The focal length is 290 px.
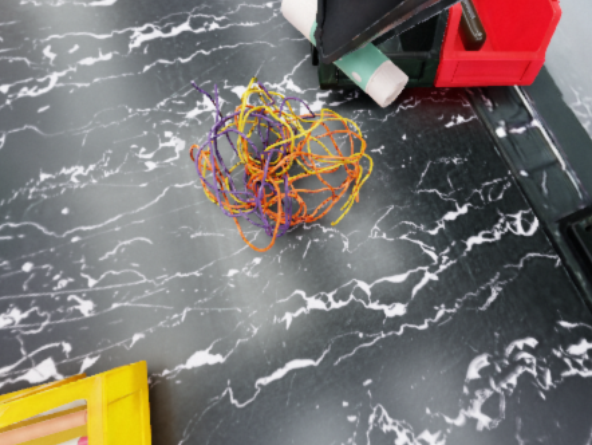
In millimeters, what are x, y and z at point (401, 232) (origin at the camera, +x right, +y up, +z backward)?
(105, -9, -264)

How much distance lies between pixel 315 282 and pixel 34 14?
0.38 m

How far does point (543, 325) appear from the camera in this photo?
0.24 metres

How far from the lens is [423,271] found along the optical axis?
255 millimetres

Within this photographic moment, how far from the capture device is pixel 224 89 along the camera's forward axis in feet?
1.00

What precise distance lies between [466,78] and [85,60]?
0.38m

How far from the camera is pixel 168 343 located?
248mm

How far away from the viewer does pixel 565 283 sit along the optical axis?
9.75 inches

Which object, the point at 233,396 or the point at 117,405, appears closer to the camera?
the point at 117,405

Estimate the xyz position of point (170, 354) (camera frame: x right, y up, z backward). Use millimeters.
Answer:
(-92, -102, -246)

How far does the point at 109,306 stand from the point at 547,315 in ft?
1.27

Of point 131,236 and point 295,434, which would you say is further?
point 131,236

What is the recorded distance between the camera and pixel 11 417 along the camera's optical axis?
169 millimetres

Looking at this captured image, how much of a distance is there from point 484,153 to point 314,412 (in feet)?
0.99

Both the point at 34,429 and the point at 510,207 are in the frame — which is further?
the point at 510,207

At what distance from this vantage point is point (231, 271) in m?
0.26

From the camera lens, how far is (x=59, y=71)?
309 mm

